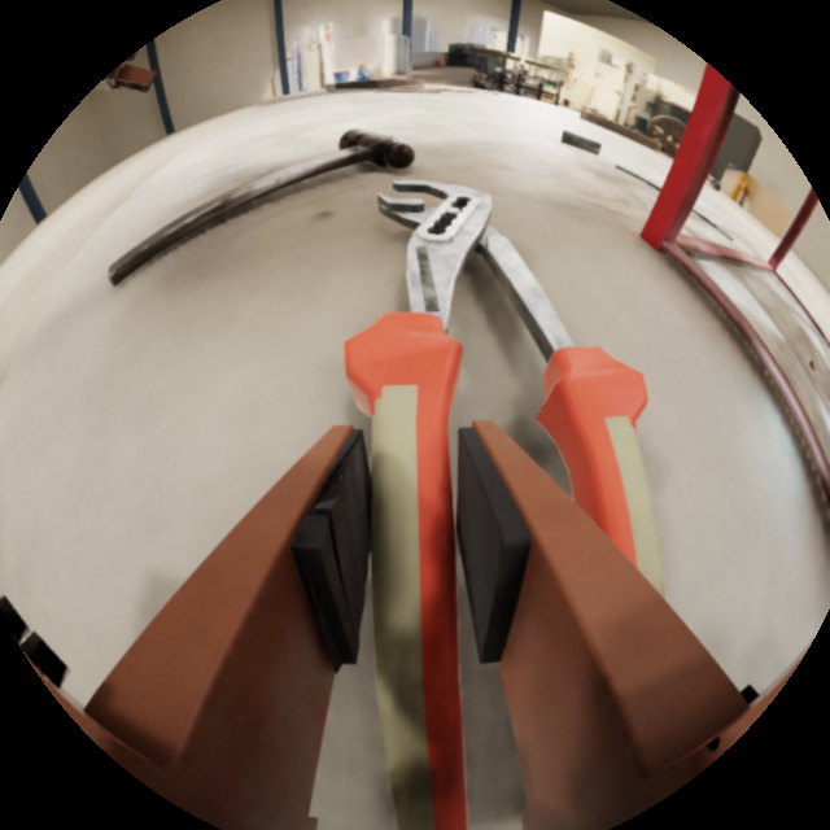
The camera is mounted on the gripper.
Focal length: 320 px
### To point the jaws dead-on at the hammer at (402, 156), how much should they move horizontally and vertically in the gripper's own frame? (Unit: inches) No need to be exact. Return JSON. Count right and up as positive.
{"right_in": 0, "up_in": 7}

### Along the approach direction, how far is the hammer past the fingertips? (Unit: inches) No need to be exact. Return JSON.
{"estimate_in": 8}

